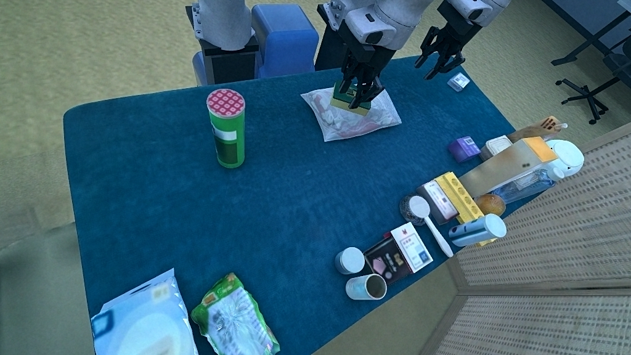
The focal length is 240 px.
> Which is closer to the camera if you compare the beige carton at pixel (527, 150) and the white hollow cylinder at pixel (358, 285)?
the white hollow cylinder
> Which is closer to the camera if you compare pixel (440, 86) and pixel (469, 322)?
pixel (440, 86)
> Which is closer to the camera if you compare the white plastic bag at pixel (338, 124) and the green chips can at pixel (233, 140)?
the green chips can
